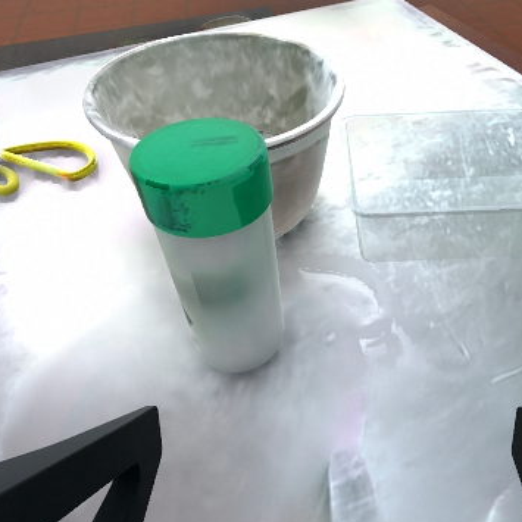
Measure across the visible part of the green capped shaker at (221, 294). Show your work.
Actual size ≈ 5.6 cm
Opposite edges: (181, 301), (279, 284)
Size in pixels = √((279 - 181)² + (301 - 284)²) = 99 px
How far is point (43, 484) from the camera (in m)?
0.073
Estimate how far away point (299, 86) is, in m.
0.407
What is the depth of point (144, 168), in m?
0.208
